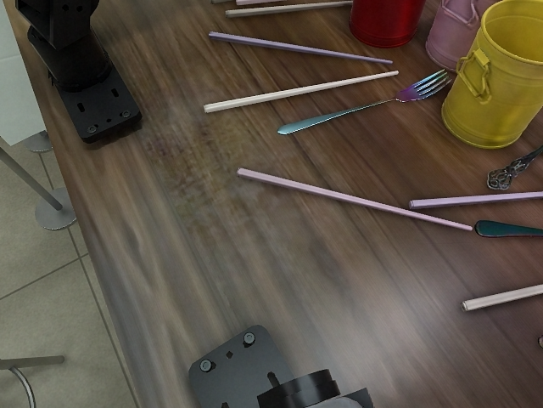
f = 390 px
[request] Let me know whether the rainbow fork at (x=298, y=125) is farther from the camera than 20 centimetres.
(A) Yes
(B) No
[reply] (A) Yes
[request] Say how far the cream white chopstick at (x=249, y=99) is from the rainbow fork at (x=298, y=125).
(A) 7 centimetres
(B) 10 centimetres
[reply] (A) 7 centimetres
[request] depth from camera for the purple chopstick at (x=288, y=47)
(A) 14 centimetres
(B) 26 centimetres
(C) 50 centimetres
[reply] (C) 50 centimetres
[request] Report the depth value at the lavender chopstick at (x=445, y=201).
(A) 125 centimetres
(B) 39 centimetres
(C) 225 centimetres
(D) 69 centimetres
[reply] (B) 39 centimetres
